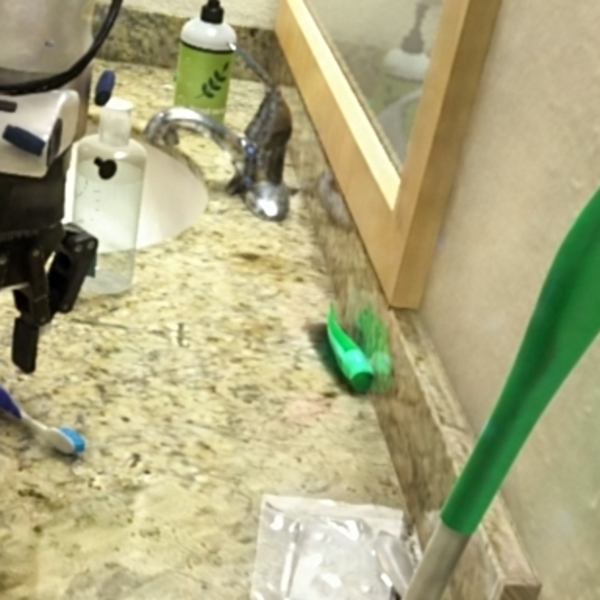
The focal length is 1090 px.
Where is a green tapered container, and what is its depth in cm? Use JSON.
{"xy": [346, 357], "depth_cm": 88.4}
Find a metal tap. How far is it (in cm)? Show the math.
Location: (266, 180)
Endpoints: (167, 106), (288, 192)
Span in the image = √((288 − 167)² + (192 − 106)²) = 148 px
Physical span ≈ 15.9 cm
Depth = focal length × physical span ÷ span in the image = 1090 × 15.9 ÷ 148 = 117.1 cm
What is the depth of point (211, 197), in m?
1.177
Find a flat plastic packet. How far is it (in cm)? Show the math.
Location: (332, 546)
Endpoints: (256, 547), (377, 562)
Span in the image = √((377 − 256)² + (562 − 547)²) = 122 px
Physical span ≈ 7.8 cm
Depth = focal length × physical span ÷ span in the image = 1090 × 7.8 ÷ 122 = 69.7 cm
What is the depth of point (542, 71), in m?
0.638
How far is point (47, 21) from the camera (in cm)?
59.8
